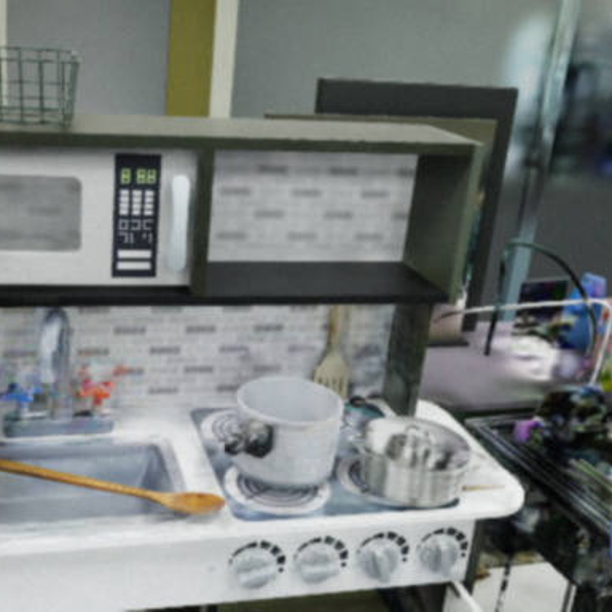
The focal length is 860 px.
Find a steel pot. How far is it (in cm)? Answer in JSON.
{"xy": [423, 485], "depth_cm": 90.5}
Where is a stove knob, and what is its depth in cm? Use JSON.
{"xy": [254, 568], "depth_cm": 89.0}
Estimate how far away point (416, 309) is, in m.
1.076
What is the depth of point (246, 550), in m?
0.893
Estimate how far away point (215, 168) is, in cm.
102.1
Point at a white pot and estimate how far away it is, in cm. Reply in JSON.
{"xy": [286, 431], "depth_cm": 90.8}
